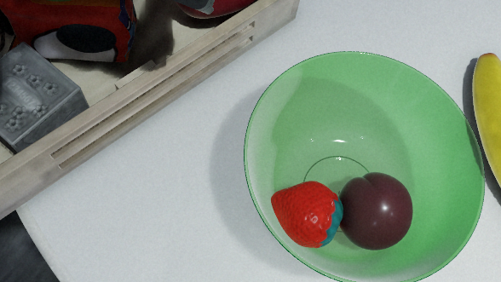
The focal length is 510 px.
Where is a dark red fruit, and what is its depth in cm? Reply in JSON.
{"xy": [376, 210], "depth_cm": 33.0}
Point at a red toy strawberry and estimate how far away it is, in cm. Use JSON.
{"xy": [313, 228], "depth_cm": 32.6}
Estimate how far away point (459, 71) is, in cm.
45.7
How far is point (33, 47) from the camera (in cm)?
37.1
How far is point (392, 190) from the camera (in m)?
0.338
